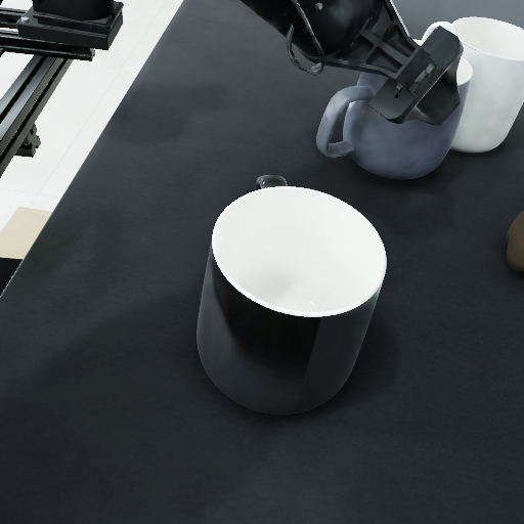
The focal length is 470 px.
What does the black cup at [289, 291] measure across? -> roughly 8.0 cm
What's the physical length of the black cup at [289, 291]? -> roughly 11.9 cm
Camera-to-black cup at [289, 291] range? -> roughly 30.3 cm
